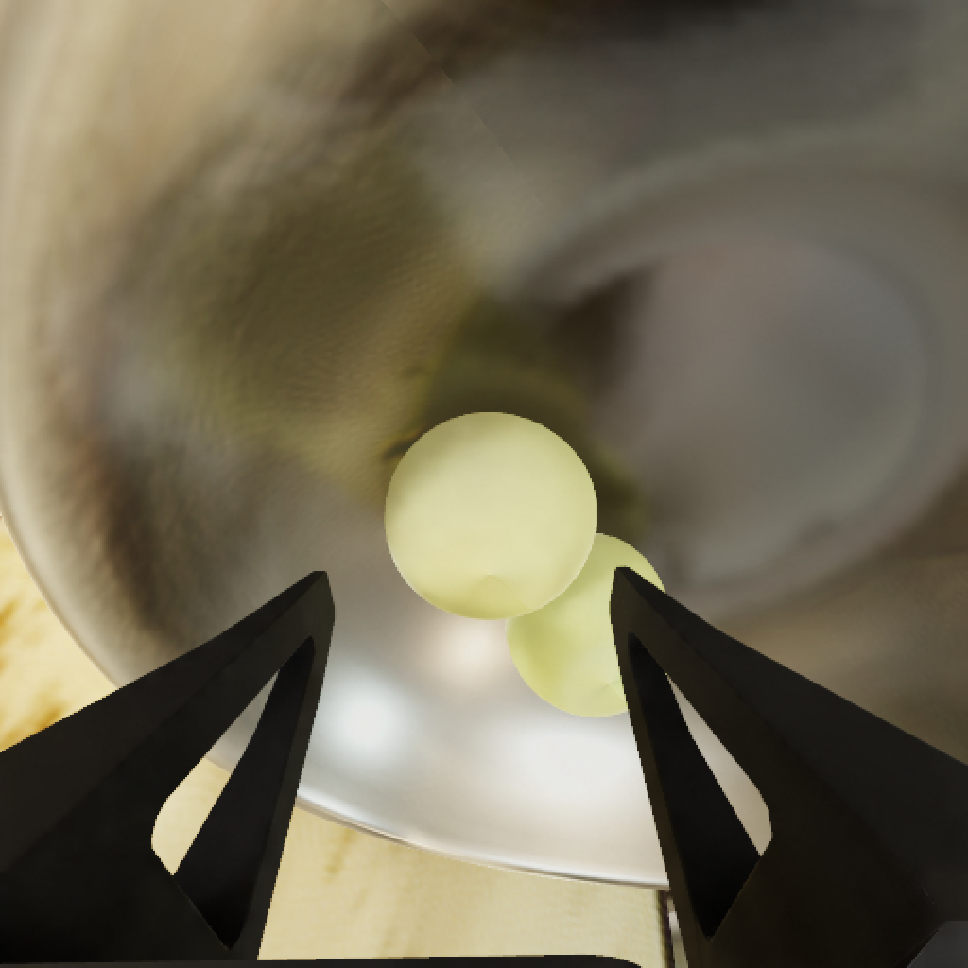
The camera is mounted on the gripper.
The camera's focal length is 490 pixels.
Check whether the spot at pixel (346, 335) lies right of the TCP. no
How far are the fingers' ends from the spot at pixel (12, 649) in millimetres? 144
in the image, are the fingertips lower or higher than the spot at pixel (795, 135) lower
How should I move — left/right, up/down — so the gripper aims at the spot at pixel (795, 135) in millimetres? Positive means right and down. (62, -90)
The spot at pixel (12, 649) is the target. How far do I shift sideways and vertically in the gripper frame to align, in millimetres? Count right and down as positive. (-139, 37)
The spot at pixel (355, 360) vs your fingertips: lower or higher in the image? higher
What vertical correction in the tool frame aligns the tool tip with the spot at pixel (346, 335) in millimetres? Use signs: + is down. -54
